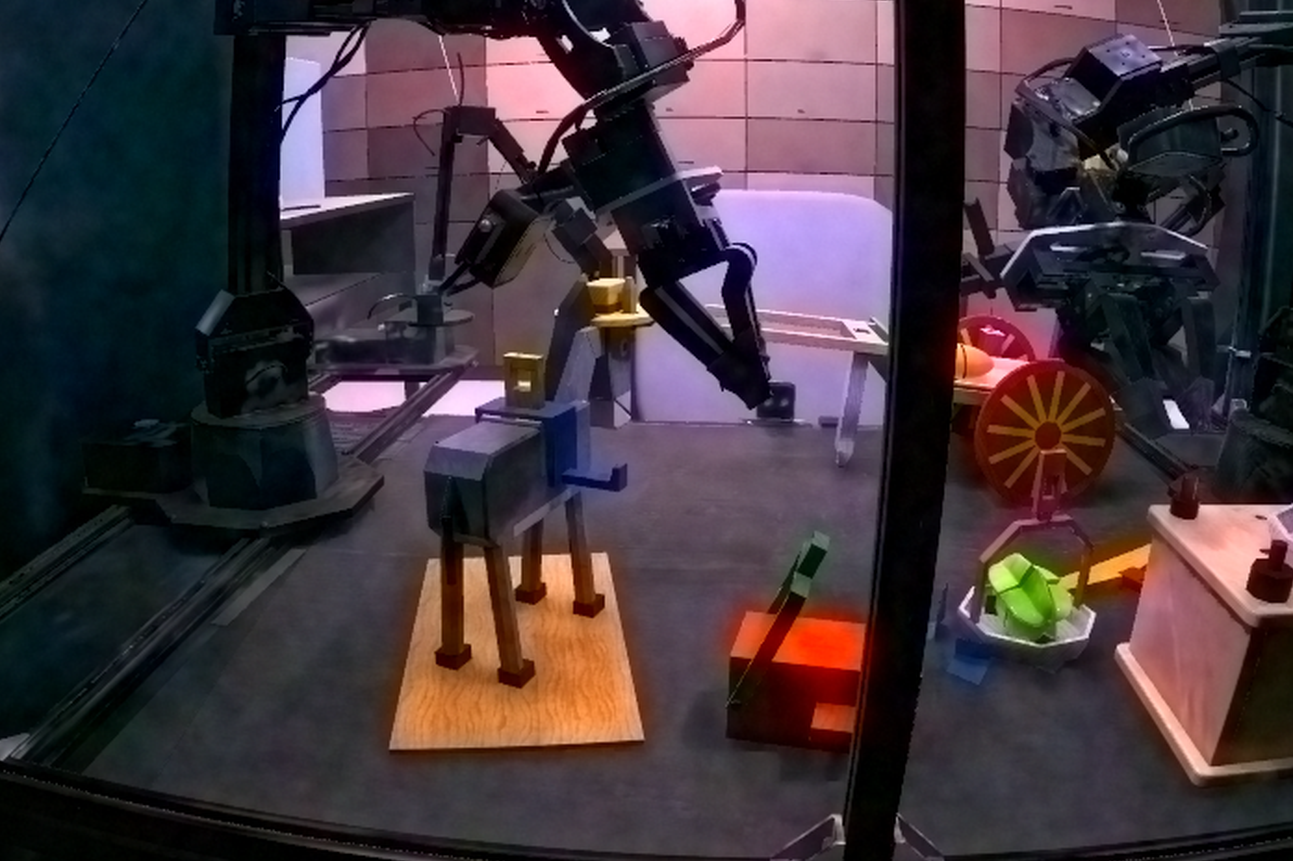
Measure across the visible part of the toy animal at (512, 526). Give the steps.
Physical size ≈ 16.1 cm
Opposite edges: (506, 417), (523, 686)
Size in the image = sqrt((523 - 506)^2 + (686 - 417)^2) = 270 px
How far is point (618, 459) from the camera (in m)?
0.960
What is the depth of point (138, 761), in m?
0.461
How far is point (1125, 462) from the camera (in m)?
0.918
